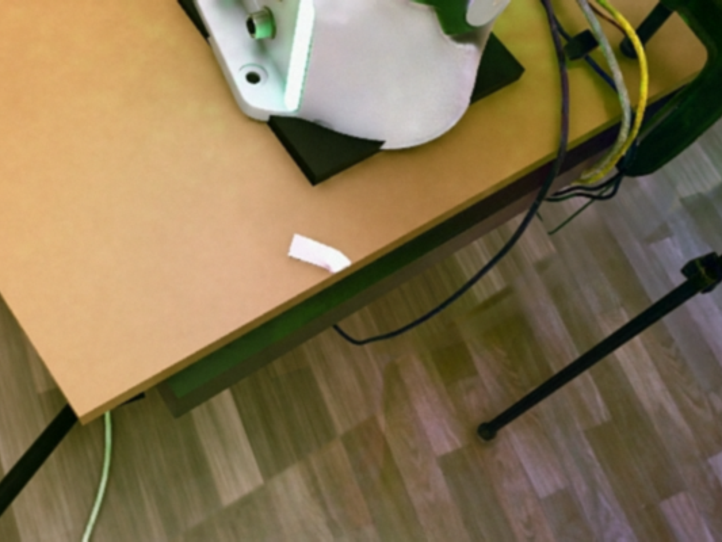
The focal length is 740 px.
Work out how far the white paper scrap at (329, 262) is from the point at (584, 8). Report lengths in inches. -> 10.2 inches
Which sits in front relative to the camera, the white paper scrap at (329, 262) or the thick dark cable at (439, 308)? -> the white paper scrap
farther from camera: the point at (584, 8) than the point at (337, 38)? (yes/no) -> yes
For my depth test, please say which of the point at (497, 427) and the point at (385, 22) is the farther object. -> the point at (497, 427)
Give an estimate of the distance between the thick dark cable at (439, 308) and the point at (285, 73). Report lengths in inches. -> 11.3 inches
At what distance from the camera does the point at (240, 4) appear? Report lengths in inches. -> 17.2 inches
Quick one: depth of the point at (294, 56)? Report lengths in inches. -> 15.2 inches
